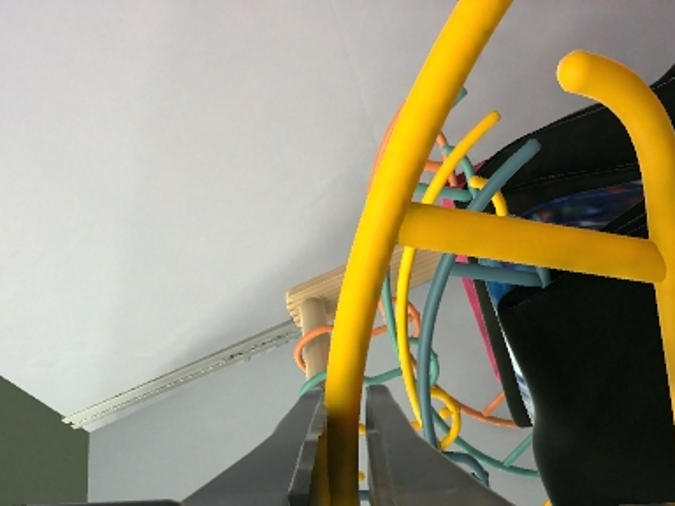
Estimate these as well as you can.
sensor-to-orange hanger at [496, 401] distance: 24.1 inches
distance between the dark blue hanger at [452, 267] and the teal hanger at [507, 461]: 12.7 inches
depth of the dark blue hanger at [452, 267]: 12.3 inches
